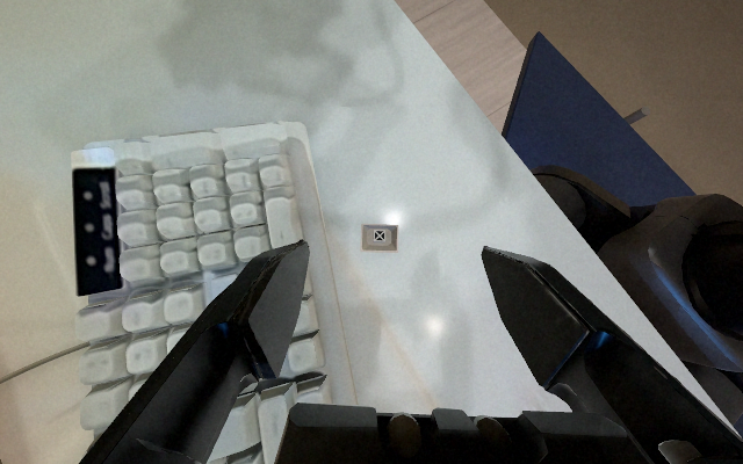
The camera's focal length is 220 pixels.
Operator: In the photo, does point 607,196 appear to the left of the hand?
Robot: no
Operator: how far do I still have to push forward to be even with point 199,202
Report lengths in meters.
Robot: 0.023m
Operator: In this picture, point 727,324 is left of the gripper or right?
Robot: right
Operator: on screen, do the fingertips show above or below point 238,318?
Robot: above
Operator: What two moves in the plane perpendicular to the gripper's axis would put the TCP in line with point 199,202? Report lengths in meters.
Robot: left 0.106m, then up 0.013m
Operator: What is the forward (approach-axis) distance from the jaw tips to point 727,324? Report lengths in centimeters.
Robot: 2.7cm
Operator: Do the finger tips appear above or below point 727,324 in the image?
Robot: above
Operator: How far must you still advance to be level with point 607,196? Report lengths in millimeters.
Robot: 139mm
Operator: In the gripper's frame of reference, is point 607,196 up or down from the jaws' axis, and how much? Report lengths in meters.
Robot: down 0.025m
